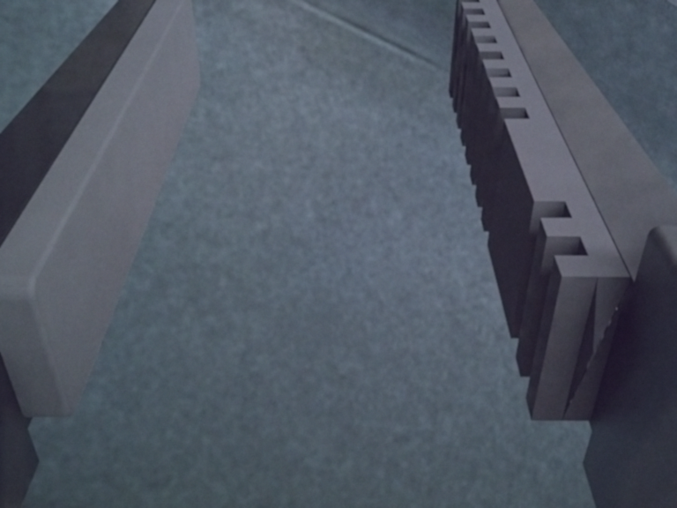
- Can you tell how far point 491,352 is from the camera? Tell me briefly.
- I'd estimate 45.9 inches.
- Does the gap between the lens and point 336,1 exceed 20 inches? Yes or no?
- Yes
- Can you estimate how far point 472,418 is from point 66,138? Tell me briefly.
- Estimated: 44.5 inches.
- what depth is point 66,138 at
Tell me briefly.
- Somewhere near 2.2 inches.
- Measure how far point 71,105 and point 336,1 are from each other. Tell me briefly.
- Roughly 45.4 inches in a straight line.
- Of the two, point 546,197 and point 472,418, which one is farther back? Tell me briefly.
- I think point 472,418.
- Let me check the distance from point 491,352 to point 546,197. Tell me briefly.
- Close to 45.2 inches.
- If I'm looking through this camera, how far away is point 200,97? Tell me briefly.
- About 41.4 inches from the camera.
